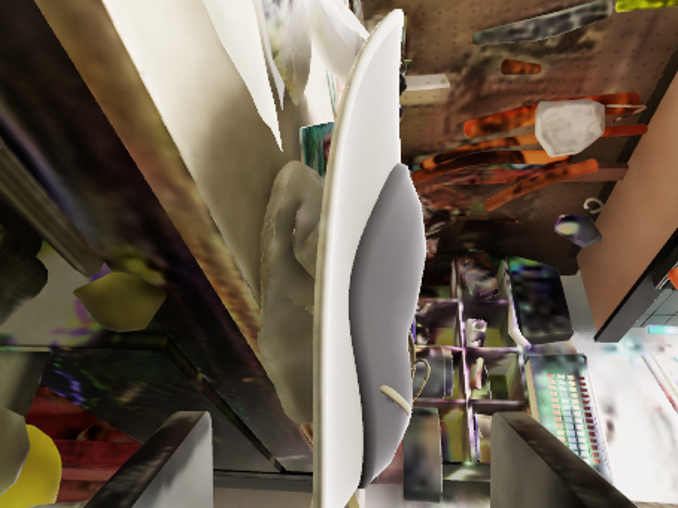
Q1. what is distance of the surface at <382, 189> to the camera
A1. From the viewpoint of this photo, the surface at <382, 189> is 242 mm away.

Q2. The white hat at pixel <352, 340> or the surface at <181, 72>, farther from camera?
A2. Comparing how far the white hat at pixel <352, 340> and the surface at <181, 72> are from the camera, the farther is the white hat at pixel <352, 340>.

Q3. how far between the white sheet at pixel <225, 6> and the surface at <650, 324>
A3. Straight-line distance, the white sheet at pixel <225, 6> to the surface at <650, 324>: 1164 mm.

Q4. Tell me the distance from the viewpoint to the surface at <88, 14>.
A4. The estimated depth of the surface at <88, 14> from the camera is 129 mm.

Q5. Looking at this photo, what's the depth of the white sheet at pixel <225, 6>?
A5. The white sheet at pixel <225, 6> lies at roughly 202 mm from the camera.

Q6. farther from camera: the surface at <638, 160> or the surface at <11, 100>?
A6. Looking at the surface at <638, 160> and the surface at <11, 100>, the one further back is the surface at <638, 160>.

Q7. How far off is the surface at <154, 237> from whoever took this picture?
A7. From where the picture was taken, the surface at <154, 237> is about 231 mm away.

